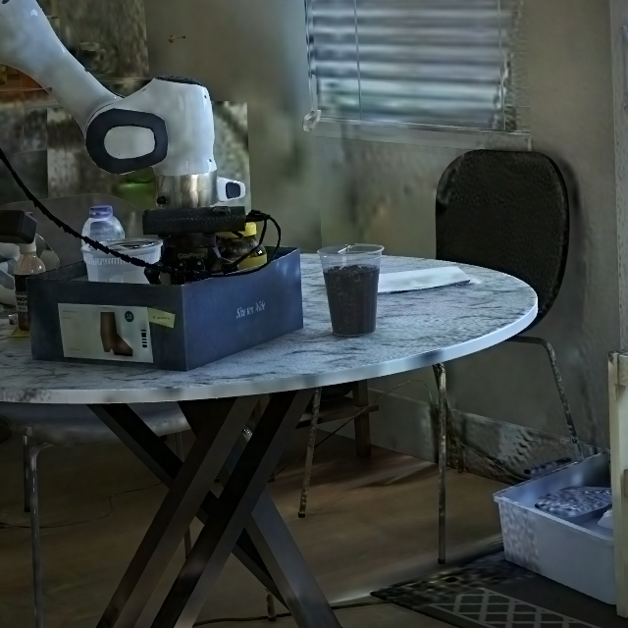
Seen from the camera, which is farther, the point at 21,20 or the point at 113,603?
the point at 113,603

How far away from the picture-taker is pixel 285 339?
283.0 centimetres

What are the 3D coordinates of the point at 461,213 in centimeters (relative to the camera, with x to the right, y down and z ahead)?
(34.1, -23.2, 459.8)

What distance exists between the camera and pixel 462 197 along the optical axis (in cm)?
459.0

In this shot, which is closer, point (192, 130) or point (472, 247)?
point (192, 130)

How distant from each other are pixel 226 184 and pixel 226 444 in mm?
438

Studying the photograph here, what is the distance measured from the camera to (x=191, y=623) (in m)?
3.03

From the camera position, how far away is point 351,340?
2.79m

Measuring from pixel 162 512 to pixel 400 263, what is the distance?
0.63 meters

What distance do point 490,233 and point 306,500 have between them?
0.74m

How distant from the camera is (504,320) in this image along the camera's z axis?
112.84 inches

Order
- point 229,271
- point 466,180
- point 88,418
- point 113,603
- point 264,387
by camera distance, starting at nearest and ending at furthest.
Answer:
point 264,387
point 229,271
point 113,603
point 88,418
point 466,180

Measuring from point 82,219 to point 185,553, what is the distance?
77.1 centimetres

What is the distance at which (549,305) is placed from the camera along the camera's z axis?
4.36 meters

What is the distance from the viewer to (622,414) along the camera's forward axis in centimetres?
368.5

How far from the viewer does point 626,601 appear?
376.4 centimetres

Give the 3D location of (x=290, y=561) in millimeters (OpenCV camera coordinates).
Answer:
(-36, 387, 3114)
